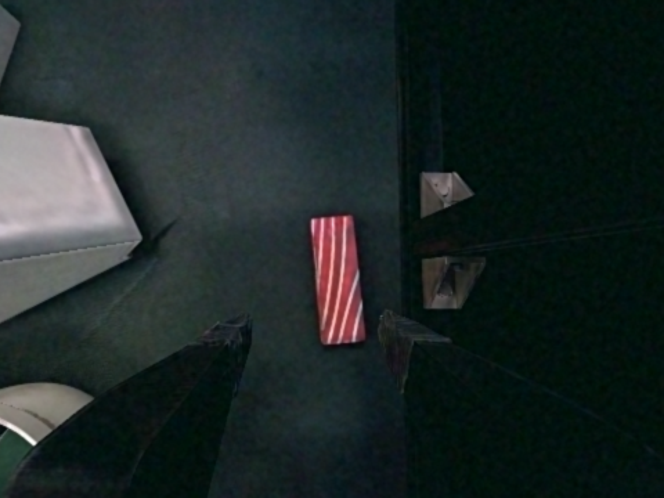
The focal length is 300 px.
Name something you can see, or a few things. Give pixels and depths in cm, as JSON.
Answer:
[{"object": "red striped block", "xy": [338, 242], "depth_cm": 18.5}]

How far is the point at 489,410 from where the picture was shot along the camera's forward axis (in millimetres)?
66

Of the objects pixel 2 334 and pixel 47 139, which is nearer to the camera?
pixel 47 139

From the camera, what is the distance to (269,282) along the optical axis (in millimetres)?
188

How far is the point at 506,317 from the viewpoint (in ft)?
0.472

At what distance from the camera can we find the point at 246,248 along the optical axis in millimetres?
188

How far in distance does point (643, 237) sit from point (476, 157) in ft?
0.285

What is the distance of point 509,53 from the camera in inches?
5.64

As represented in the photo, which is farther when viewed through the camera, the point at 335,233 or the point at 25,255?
the point at 335,233

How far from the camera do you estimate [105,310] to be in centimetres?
17.3

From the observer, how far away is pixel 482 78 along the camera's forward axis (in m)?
0.162

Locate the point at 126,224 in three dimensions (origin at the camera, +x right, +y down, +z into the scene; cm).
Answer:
(-11.2, -1.3, 15.1)

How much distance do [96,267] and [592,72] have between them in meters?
0.231

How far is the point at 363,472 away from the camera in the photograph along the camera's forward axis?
0.186 metres

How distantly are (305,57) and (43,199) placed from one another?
175 millimetres

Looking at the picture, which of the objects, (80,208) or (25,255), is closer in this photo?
(25,255)

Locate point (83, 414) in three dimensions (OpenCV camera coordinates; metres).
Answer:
(-0.049, 0.032, 0.054)

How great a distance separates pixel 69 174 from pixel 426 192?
7.33 inches
